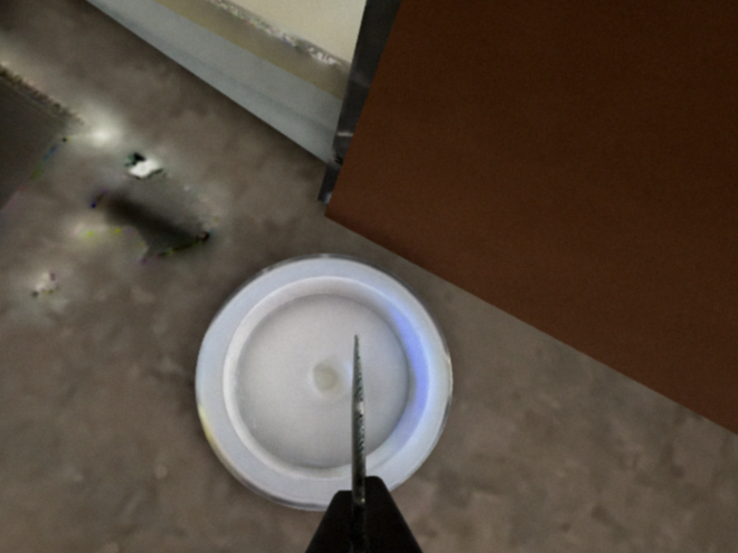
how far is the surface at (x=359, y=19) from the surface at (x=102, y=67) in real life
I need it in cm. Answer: about 9.7 cm
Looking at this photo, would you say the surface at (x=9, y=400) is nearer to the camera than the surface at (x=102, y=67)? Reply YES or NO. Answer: YES
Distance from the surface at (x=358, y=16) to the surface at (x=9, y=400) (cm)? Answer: about 14.9 cm
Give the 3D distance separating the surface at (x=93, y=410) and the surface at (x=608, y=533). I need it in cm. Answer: about 17.4 cm
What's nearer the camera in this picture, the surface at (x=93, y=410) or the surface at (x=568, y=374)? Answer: the surface at (x=93, y=410)
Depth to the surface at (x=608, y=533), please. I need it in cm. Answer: about 18.8 cm
